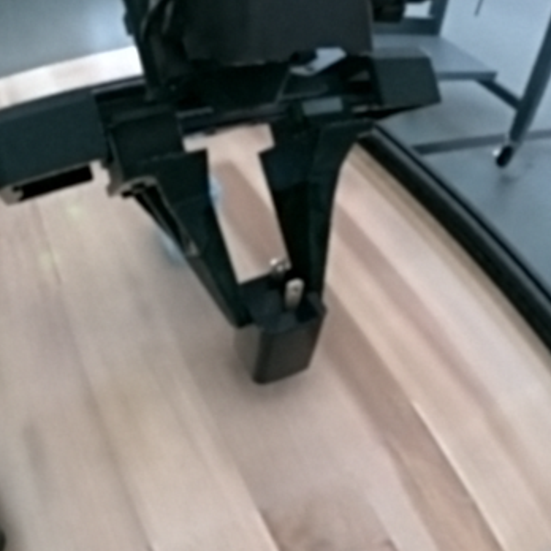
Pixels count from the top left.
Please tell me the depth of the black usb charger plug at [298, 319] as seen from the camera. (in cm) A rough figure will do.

20 centimeters

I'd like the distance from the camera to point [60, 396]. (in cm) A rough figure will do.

22 centimeters

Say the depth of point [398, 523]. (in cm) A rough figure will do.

20 centimeters

